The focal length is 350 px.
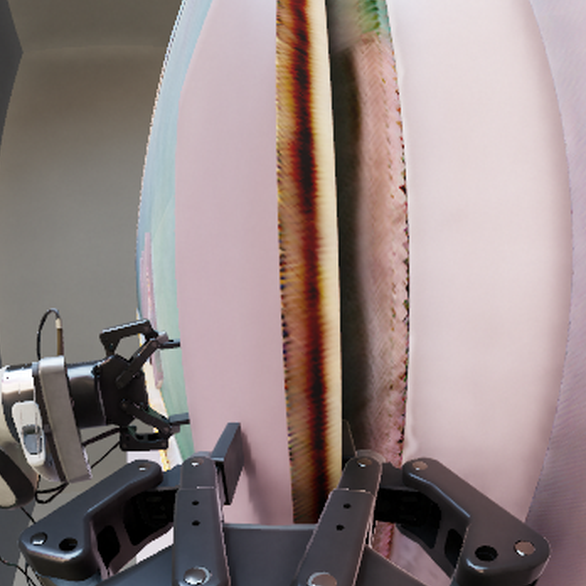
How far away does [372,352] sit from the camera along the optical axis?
0.16 meters

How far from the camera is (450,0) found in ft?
0.36

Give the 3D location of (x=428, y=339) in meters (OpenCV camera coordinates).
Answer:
(0.060, 0.020, 0.145)

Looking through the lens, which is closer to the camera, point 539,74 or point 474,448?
point 539,74

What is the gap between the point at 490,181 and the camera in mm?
112

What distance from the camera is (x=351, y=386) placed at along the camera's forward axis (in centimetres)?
15.7

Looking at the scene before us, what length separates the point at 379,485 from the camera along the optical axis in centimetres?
9.8

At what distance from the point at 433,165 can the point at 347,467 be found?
0.410ft

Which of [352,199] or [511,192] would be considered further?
[352,199]

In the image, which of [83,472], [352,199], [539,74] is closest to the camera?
[539,74]

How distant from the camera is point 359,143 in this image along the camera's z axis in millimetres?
151

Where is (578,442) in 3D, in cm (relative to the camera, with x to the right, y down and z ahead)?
(7.7, 3.8, 6.5)

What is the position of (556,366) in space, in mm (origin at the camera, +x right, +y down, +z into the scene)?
(87, 22, 90)

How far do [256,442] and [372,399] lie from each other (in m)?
0.06

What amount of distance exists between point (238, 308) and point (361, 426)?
0.272 ft

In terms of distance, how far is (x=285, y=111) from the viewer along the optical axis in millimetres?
95

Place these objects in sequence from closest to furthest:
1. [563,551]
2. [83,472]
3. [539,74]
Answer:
[563,551] → [539,74] → [83,472]

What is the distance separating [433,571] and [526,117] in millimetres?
214

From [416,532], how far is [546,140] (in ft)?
0.46

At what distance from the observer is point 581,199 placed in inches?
2.60

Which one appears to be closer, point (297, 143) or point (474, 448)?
point (297, 143)

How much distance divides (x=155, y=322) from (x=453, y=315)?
1104mm

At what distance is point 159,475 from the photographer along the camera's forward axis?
10.1 cm
